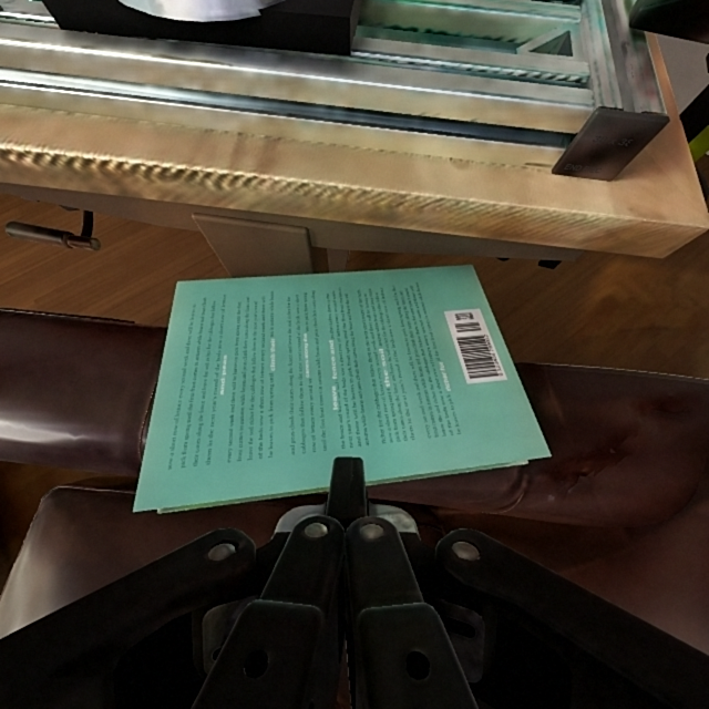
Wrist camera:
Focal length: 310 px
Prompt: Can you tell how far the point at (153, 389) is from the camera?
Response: Approx. 8.8 in

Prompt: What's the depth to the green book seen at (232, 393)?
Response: Approx. 7.6 in

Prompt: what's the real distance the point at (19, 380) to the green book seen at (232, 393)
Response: Approx. 6.6 in

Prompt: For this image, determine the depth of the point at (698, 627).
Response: Approx. 7.3 in

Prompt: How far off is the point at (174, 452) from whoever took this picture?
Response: Approx. 6.9 in

